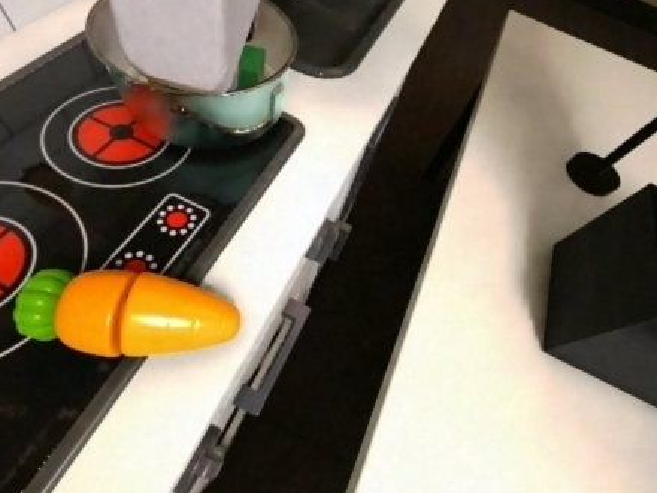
[request] What's the camera depth reading for pixel (24, 132)?
A: 8.2 in
B: 17.3 in
[reply] A
[request] What's the camera depth reading for pixel (81, 435)?
A: 3.9 in
B: 7.8 in
C: 10.9 in
D: 5.5 in
[reply] D
[request] What's the camera depth reading for the carrot at (199, 321)?
A: 14.5 in
B: 5.7 in
C: 23.0 in
D: 9.1 in
[reply] B
[request] What's the camera depth reading for pixel (430, 67)?
A: 52.8 in
B: 27.9 in
[reply] A
[request] What's the camera depth reading for pixel (220, 194)?
A: 18.5 in
B: 12.5 in
C: 8.4 in
[reply] C
